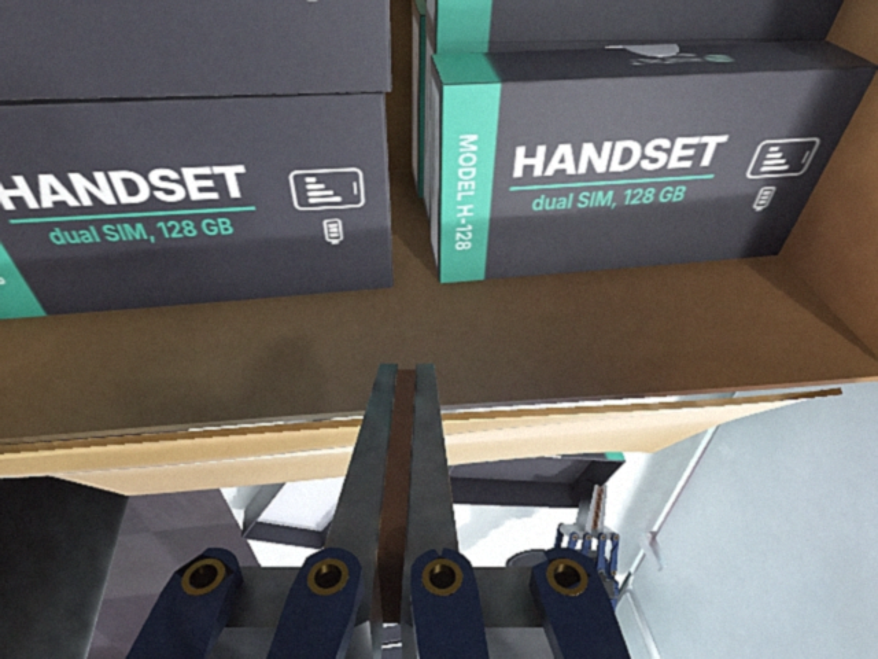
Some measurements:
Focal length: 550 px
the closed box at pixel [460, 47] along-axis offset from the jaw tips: 18 cm.
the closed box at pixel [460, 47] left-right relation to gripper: Right.
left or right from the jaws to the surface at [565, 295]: Right.
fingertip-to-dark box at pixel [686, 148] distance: 21 cm.
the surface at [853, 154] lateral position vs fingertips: Right by 21 cm.
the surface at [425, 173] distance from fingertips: 22 cm.
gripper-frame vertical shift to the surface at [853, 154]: Up by 2 cm.
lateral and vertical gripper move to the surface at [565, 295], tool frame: Right by 8 cm, then down by 5 cm.
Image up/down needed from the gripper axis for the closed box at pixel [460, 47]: Up.
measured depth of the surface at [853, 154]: 27 cm.
